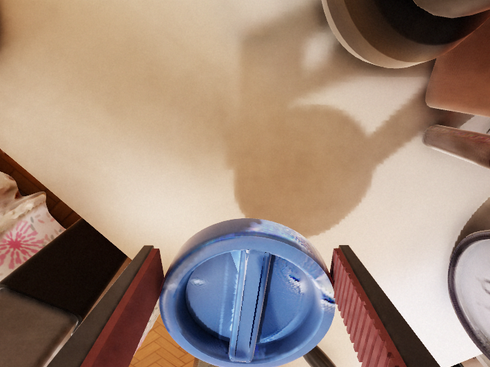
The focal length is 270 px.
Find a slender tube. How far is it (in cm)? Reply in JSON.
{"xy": [482, 145], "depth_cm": 12.9}
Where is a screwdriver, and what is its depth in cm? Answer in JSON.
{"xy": [326, 363], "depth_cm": 25.1}
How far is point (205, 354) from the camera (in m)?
0.143
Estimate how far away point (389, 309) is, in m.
0.090
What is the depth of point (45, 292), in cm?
50.0
